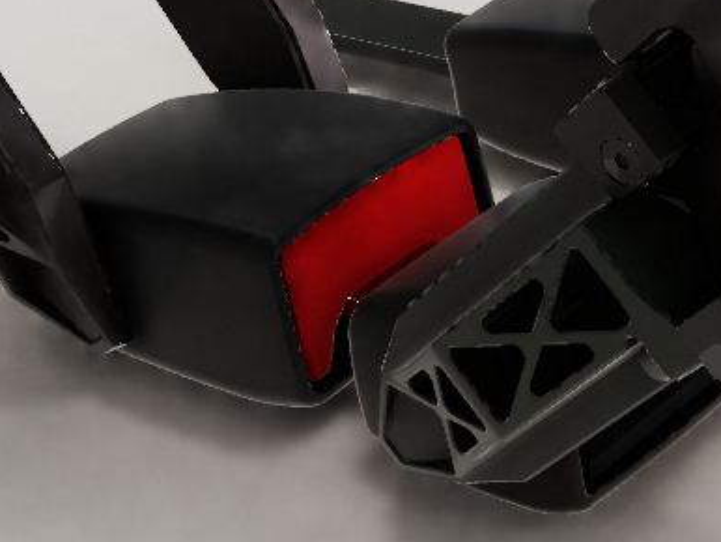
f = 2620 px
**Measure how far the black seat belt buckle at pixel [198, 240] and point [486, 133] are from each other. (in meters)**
I'd say 0.087 meters.

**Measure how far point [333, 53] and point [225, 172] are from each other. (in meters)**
I'd say 0.046 meters.

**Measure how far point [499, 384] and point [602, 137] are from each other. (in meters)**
I'd say 0.045 meters.

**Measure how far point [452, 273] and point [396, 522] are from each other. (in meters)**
I'd say 0.050 meters.

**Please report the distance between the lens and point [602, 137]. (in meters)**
0.310 meters from the camera.

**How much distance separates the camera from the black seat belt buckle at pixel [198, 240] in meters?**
Roughly 0.400 meters from the viewpoint.

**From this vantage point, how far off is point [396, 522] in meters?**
0.379 meters or so.

